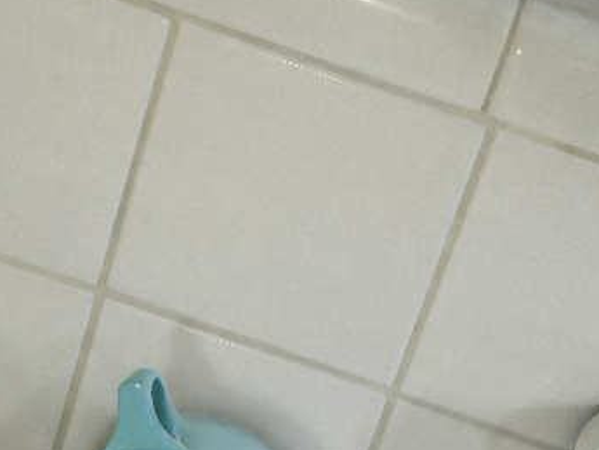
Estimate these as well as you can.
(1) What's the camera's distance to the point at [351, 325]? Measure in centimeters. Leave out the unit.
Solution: 51.2
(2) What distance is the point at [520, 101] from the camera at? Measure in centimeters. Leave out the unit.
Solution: 47.9
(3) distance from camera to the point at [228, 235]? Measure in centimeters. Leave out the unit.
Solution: 50.8
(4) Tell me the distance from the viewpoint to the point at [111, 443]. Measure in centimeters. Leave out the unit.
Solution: 46.7
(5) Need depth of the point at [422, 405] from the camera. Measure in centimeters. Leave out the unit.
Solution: 51.8
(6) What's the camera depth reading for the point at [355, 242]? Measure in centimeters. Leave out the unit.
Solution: 50.2
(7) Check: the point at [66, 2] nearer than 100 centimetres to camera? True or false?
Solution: True.
